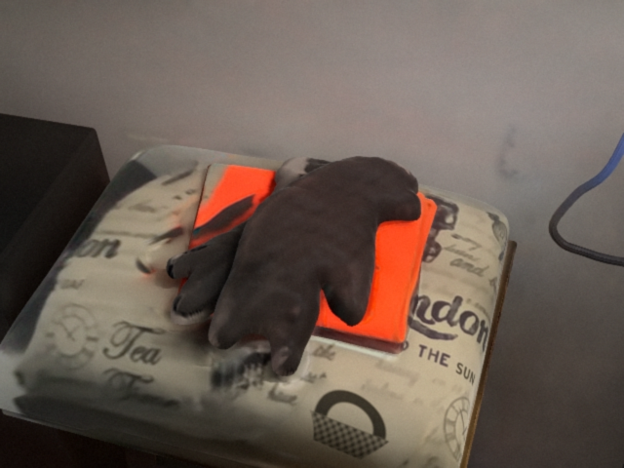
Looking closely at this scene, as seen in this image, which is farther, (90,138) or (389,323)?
(90,138)

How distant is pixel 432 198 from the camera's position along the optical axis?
35.79 inches

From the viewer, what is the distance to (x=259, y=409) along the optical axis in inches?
30.12

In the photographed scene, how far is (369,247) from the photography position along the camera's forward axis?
80.7 cm

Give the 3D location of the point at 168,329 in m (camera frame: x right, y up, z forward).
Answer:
(-0.122, -0.081, 0.803)

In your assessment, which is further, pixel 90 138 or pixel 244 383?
pixel 90 138

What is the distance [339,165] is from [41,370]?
0.317m

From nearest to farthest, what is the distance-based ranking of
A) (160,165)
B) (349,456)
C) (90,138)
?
1. (349,456)
2. (160,165)
3. (90,138)

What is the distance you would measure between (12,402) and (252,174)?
1.006ft

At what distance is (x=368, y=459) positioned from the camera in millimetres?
756

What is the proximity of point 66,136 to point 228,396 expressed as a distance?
44.5 cm

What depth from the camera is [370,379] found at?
75.7 cm

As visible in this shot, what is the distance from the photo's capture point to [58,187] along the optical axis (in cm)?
102.6

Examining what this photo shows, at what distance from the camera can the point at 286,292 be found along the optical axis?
757 millimetres

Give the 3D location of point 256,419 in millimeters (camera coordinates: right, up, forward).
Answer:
(-45, -151, 769)

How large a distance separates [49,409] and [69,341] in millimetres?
79

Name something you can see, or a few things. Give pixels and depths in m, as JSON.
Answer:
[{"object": "dark gloves", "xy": [350, 198], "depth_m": 0.829}]

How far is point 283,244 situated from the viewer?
2.585ft
